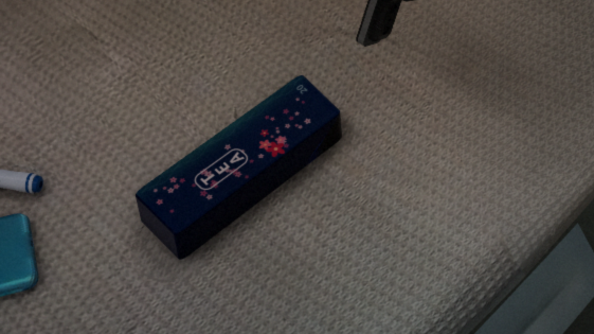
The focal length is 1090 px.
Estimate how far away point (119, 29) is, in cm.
96.4
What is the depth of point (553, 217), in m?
0.821
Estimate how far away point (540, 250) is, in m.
0.812
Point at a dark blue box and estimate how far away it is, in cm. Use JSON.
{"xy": [271, 154], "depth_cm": 81.9}
